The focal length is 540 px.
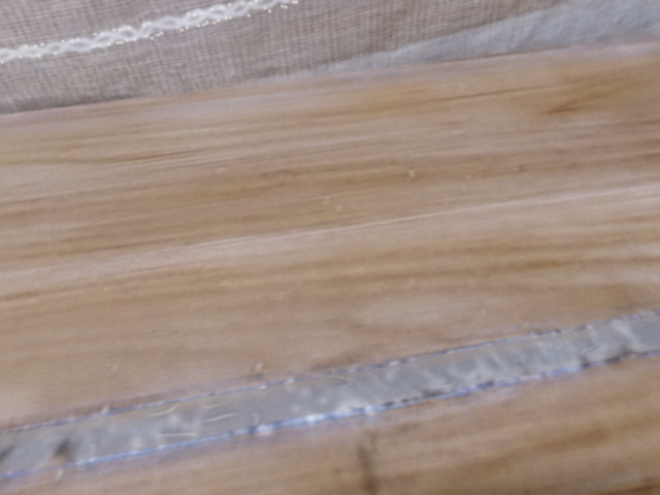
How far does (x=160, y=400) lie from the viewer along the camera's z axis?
0.722 ft

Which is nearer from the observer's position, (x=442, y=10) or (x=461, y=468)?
(x=461, y=468)

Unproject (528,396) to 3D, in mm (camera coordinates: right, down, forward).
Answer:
(78, 58, 211)

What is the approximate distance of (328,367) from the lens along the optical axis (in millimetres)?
226

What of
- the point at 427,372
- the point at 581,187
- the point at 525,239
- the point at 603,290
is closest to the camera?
the point at 427,372

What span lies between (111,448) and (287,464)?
0.068 m

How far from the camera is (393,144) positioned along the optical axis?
33.8cm

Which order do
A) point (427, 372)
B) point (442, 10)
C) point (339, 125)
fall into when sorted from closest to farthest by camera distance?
point (427, 372), point (339, 125), point (442, 10)

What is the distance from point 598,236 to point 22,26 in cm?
36.7

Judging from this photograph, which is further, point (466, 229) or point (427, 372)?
point (466, 229)

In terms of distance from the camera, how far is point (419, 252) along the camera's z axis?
0.886ft

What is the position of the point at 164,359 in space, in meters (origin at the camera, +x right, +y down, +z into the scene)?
(-0.071, 0.048, 0.234)

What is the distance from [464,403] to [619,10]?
1.187 ft

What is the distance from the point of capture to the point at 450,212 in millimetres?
290

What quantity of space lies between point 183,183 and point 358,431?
18.8 centimetres

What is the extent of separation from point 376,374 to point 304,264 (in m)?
0.072

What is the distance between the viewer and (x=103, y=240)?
0.955 ft

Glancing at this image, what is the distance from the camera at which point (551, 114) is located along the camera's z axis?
35.1 centimetres

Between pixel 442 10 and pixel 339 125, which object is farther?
pixel 442 10

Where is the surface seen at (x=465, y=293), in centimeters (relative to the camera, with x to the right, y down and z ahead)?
(6.3, 2.1, 24.9)

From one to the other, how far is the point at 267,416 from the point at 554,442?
0.354 ft

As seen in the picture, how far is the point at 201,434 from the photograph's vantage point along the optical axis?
0.684 ft

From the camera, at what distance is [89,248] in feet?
0.944
